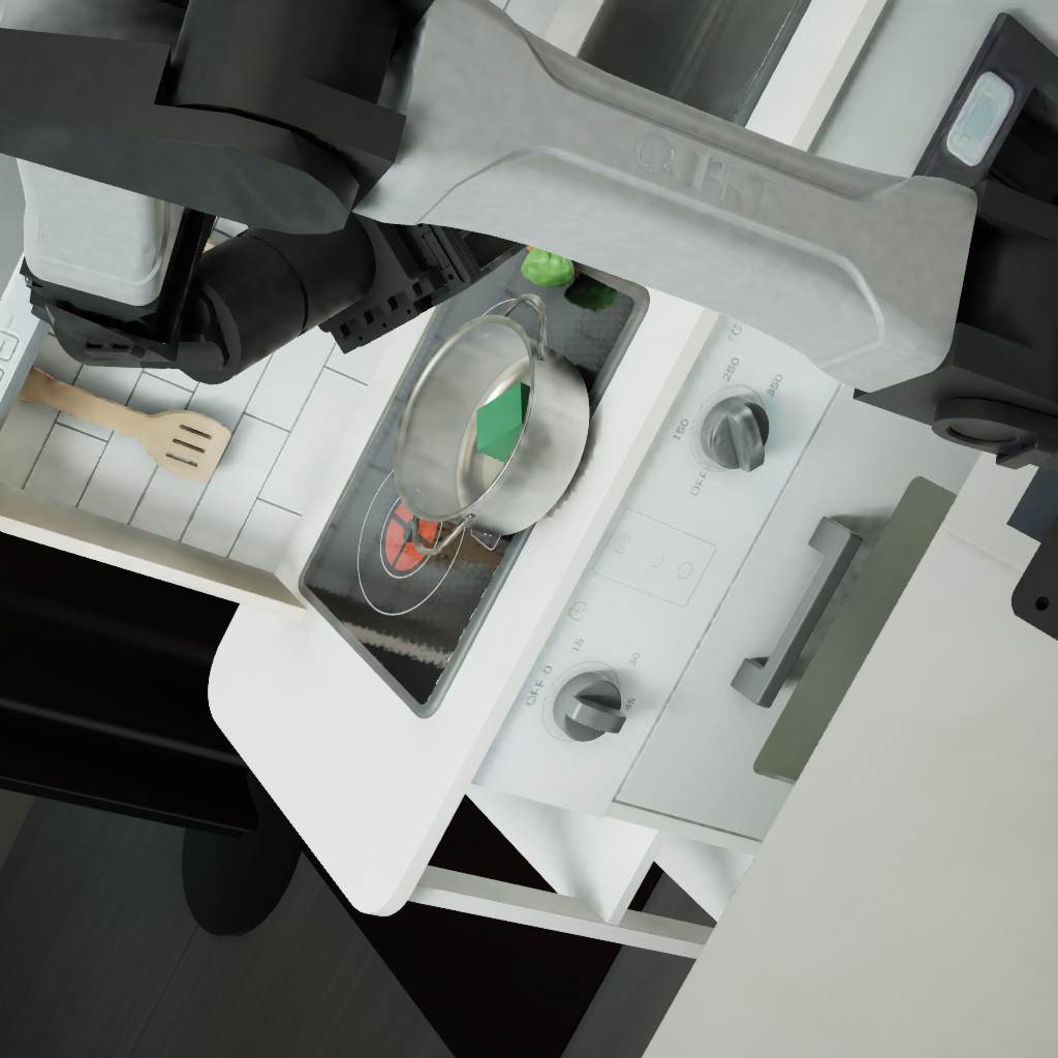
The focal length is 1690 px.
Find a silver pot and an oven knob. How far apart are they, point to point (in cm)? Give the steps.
Silver pot: pixel (546, 450), depth: about 91.0 cm
Oven knob: pixel (741, 425), depth: about 93.2 cm
Difference in the image plane: about 10.9 cm
Depth difference = 93.2 - 91.0 = 2.2 cm
Distance = sqrt(difference in the image plane^2 + depth difference^2) = sqrt(10.9^2 + 2.2^2) = 11.1 cm
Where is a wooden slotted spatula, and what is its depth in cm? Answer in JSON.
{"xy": [160, 425], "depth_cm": 104.6}
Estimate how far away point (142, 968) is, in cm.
220.2
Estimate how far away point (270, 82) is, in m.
0.48
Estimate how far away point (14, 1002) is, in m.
2.43
